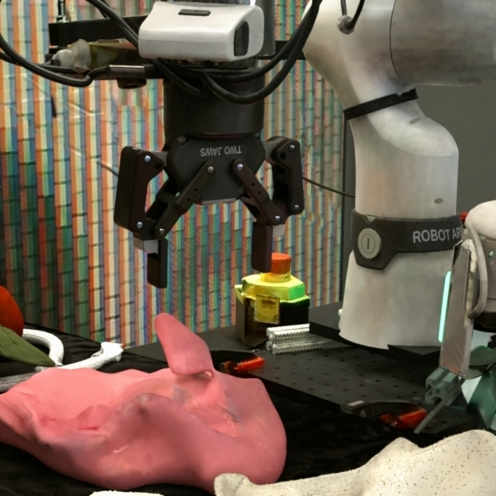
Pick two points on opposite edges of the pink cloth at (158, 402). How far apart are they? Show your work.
Physical size: about 21.4 cm
Edge pixels: (3, 393), (275, 409)
Apparent size = sqrt((275 - 3)^2 + (409 - 393)^2) = 272 px
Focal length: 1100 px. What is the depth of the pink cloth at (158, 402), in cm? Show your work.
Depth = focal length * physical size / apparent size = 1100 * 21.4 / 272 = 86.5 cm
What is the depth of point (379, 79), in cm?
116.3
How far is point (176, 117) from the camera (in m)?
0.788
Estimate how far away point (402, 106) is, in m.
1.188
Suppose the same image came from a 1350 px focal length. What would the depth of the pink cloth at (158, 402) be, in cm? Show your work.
Depth = focal length * physical size / apparent size = 1350 * 21.4 / 272 = 106.2 cm
